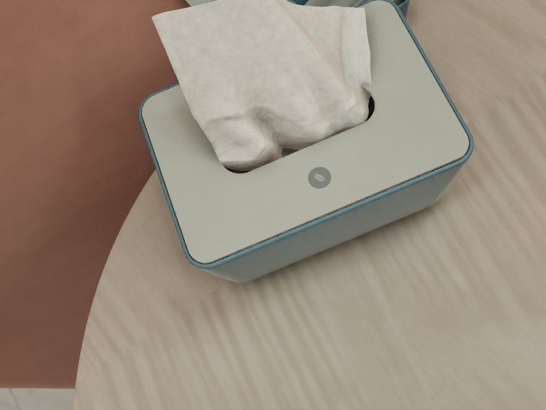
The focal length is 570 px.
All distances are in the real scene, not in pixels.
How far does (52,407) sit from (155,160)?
3.291 ft

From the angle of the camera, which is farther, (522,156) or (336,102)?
(522,156)

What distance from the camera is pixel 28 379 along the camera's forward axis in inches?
27.26

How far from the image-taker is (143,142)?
44.3 cm

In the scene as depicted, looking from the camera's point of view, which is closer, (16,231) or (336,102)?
(336,102)

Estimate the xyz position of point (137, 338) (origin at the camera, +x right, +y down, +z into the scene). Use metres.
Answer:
(-0.092, 0.091, 0.389)

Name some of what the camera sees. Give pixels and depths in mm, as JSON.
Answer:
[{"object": "tissue box", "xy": [311, 244], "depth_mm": 342}]

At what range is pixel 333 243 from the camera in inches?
14.41

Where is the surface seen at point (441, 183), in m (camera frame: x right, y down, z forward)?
(0.094, -0.012, 0.323)

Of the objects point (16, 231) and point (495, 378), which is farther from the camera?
point (16, 231)

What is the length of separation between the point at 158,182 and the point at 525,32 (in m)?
0.286

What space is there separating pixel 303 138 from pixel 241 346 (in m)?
0.147

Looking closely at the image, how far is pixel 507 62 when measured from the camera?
409mm

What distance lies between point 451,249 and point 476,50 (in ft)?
0.487

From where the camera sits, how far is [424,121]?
30.9 centimetres

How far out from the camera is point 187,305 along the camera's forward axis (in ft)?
1.281

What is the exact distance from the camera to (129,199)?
1.636 ft

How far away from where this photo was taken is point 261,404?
14.32 inches
